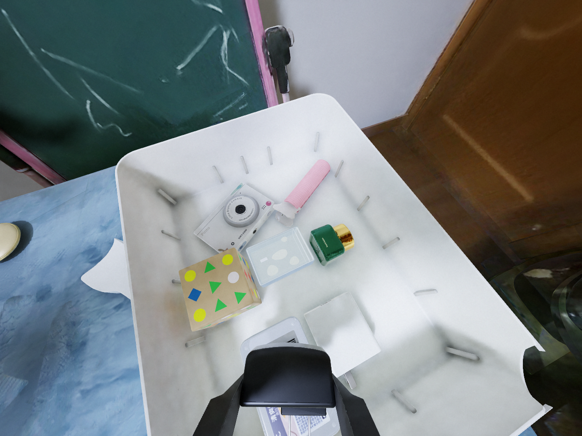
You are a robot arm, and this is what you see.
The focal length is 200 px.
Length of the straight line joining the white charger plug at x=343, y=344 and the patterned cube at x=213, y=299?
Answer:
5.0 inches
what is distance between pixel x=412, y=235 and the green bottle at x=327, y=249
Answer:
3.4 inches
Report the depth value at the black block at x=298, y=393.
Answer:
4.9 inches
